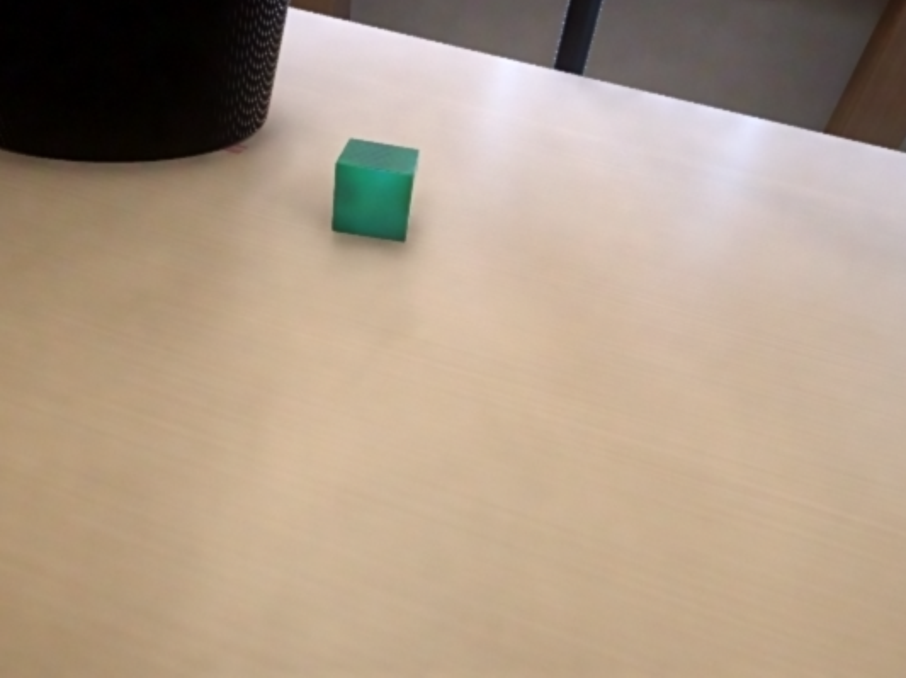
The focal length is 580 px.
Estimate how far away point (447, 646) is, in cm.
7.3
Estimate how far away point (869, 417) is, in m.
0.13
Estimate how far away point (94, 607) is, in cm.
7.0
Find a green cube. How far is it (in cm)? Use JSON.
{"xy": [379, 209], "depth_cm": 15.4}
